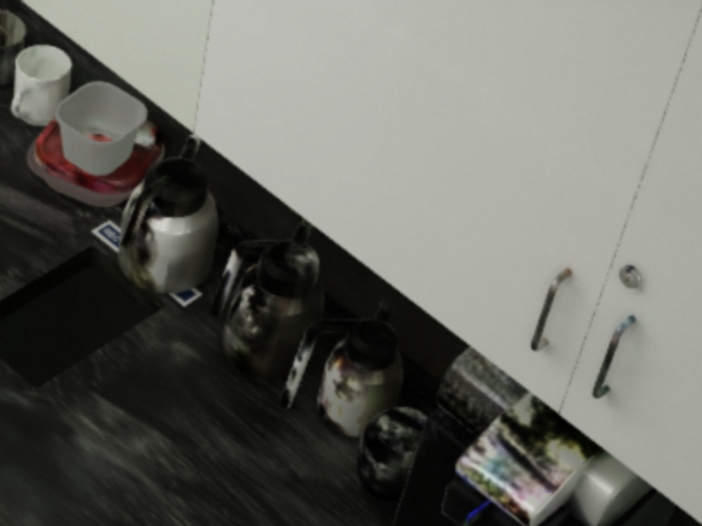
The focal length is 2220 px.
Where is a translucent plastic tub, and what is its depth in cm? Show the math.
Position in the image: (88, 106)
Edge pixels: (76, 165), (115, 86)
Span in pixels = √((115 - 76)² + (165 - 86)²) = 88 px
Physical span ≈ 12.3 cm
Distance from the camera = focal length × physical span / span in pixels = 2220 × 12.3 / 88 = 310.3 cm
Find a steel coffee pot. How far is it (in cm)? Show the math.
Position in the image: (164, 237)
Edge pixels: (161, 293), (177, 157)
Span in pixels = √((177 - 161)² + (293 - 157)²) = 137 px
Physical span ≈ 18.6 cm
Distance from the camera = focal length × physical span / span in pixels = 2220 × 18.6 / 137 = 301.4 cm
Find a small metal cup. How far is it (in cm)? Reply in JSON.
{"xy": [7, 35], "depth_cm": 325.0}
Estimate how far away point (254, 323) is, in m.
2.83
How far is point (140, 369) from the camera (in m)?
2.87
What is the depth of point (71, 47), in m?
3.18
